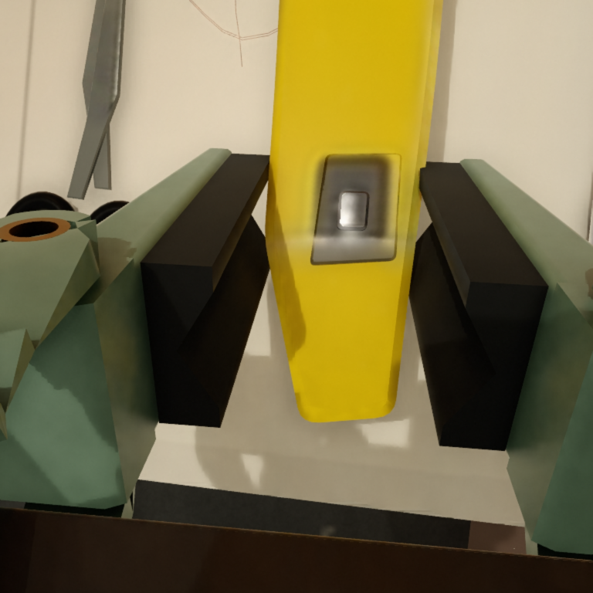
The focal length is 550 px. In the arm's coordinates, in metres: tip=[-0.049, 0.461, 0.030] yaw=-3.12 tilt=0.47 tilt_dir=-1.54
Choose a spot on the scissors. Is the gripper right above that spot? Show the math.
Scissors: at (107, 49)
Where the gripper would land: (339, 238)
Gap right in the image: about -0.063 m
Gap up in the image: about 0.045 m
Image right, in the arm's axes = (cos(yaw), sin(yaw)) = (cos(-3.12), sin(-3.12)) = (-1.000, -0.022)
Image up, in the arm's axes = (-sin(yaw), cos(yaw)) = (0.022, -1.000)
Move = gap right * image right + gap up * image up = -0.063 * (-1.000, -0.022) + 0.045 * (0.022, -1.000) = (0.064, -0.044) m
New position = tip + move = (-0.049, 0.461) + (0.064, -0.044) = (0.015, 0.417) m
Length of the move = sqrt(0.064^2 + (-0.044)^2) = 0.078 m
Lined up (within 0.02 m)? 0.078 >= 0.02, so no
